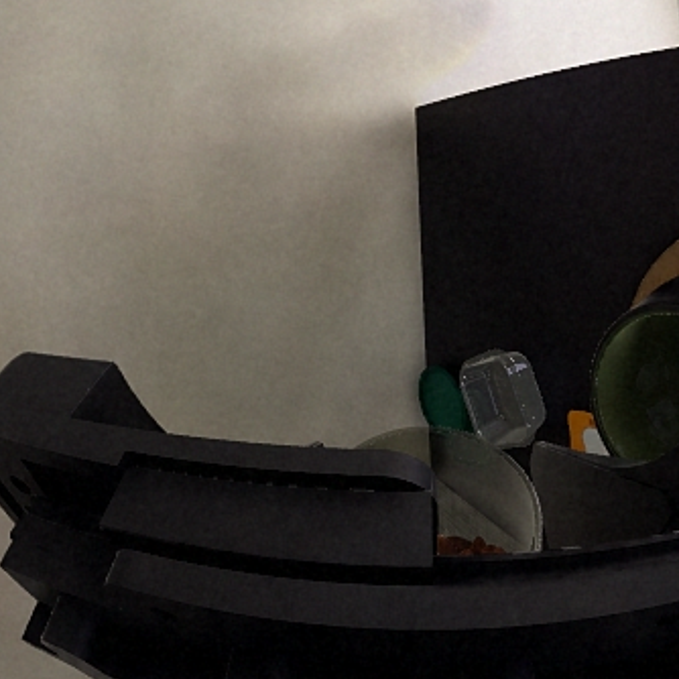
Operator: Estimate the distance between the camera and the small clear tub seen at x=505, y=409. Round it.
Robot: Depth: 45 centimeters.
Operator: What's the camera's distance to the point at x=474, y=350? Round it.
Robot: I'd estimate 48 centimeters.
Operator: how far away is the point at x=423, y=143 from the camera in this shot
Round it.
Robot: It's 49 centimeters away.
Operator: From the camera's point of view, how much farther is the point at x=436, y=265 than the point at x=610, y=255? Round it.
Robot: The point at x=436, y=265 is 21 centimeters farther back.
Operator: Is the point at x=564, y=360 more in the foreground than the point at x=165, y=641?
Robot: No.
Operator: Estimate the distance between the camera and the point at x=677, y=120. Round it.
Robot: 22 centimeters from the camera.
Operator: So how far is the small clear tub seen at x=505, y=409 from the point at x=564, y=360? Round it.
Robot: Somewhere around 10 centimeters.
